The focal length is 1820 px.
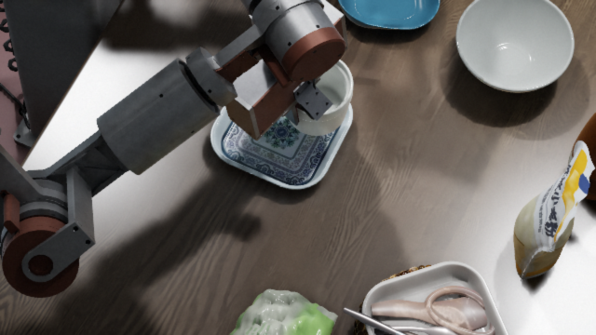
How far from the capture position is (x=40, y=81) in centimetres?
249.5

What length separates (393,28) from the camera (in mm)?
2258

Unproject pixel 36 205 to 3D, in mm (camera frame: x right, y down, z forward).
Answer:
(-256, 37, 1784)

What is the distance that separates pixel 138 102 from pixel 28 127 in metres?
0.889

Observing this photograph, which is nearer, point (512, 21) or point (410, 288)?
point (410, 288)

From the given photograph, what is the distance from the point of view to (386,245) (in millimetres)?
2155

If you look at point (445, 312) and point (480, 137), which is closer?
point (445, 312)

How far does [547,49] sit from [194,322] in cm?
55.9

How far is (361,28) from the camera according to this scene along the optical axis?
2.287m

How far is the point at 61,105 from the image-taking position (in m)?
2.225

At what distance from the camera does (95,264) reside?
2132 millimetres

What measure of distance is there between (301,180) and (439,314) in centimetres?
24.5

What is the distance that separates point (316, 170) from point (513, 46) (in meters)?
0.303

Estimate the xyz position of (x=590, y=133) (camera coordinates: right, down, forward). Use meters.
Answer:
(0.336, -0.039, 2.083)

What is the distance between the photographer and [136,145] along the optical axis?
1816 millimetres

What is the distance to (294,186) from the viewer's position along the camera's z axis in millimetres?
2158
